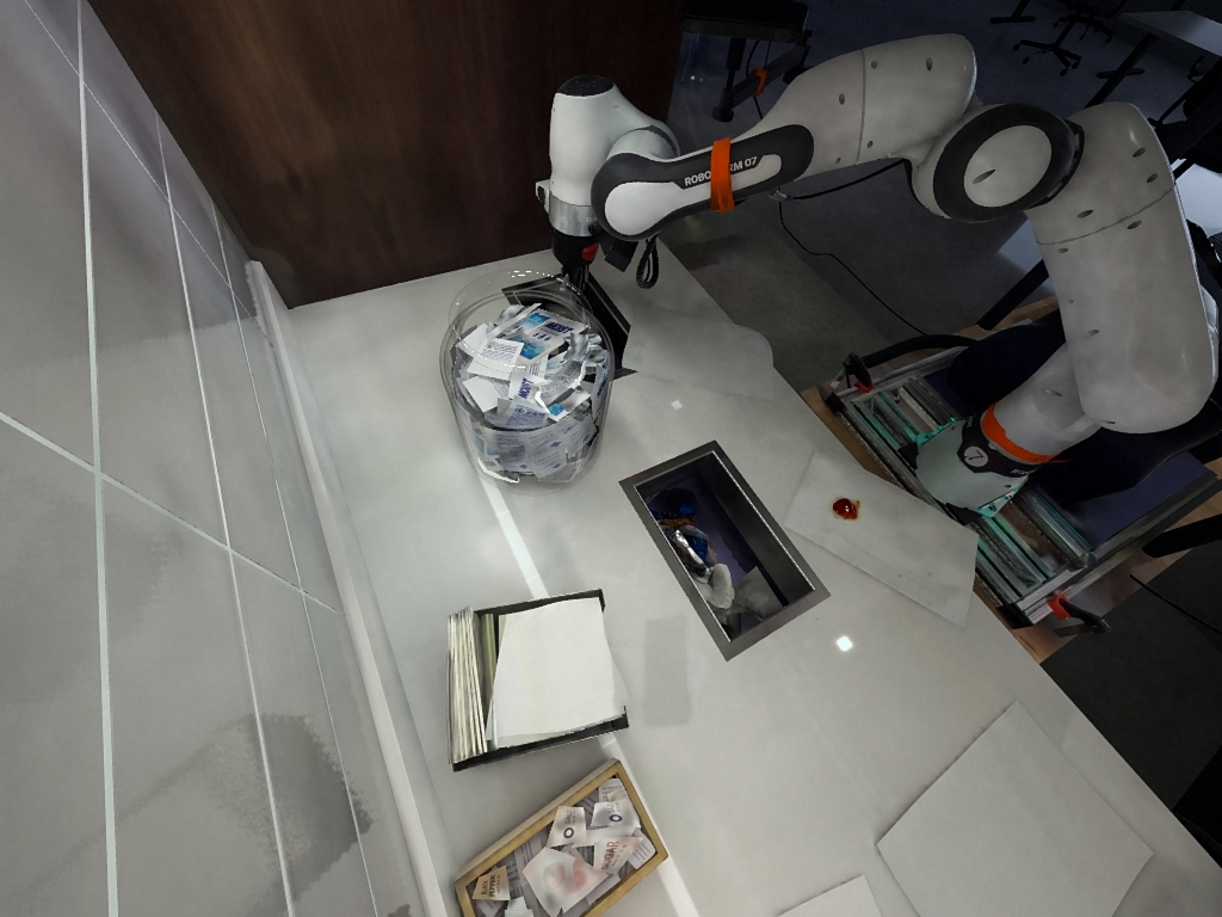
Before the grasp: does the napkin at (544, 687) fit within a 20 centimetres grip aperture? (Y/N)
Answer: Y
Please give distance of the white paper sheet at (1056, 836) from the wooden box at (600, 902). Report lengths in cm. Round it. Write numbers in words.
Answer: fifty-four centimetres
